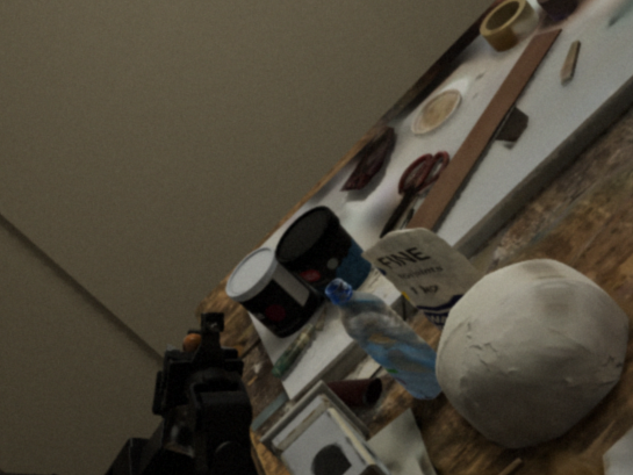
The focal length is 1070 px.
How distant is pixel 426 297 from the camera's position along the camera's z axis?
1.526 metres

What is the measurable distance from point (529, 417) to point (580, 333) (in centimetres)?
11.9

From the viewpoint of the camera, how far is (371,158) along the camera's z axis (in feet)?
6.649

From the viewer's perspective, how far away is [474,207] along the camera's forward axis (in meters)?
1.717

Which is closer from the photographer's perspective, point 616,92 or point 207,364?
point 207,364

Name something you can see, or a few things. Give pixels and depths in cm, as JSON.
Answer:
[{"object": "white dome", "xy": [495, 360], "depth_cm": 129.6}, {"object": "clear plastic water bottle", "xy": [366, 321], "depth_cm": 143.8}, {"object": "brown wooden strip", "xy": [496, 119], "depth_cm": 184.4}, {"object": "white sheet", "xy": [409, 446], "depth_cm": 147.8}, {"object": "white box-like structure", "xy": [316, 462], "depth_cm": 149.8}]

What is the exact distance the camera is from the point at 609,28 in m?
1.806

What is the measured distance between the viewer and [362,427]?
1.561 metres

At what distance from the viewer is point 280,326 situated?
1.835m

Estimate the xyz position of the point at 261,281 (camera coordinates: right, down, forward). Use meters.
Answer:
(-0.091, 0.074, 1.784)

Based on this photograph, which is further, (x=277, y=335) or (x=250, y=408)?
(x=277, y=335)

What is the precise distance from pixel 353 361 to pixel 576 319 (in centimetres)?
50.4

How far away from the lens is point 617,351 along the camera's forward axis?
1305mm

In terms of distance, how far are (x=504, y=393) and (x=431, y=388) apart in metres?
0.217

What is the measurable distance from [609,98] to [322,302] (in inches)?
22.97

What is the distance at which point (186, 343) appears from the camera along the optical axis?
1.493m

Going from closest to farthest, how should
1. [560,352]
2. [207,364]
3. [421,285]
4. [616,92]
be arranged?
[560,352], [207,364], [421,285], [616,92]

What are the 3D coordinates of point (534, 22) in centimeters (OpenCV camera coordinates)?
(40.8, -40.1, 199.3)
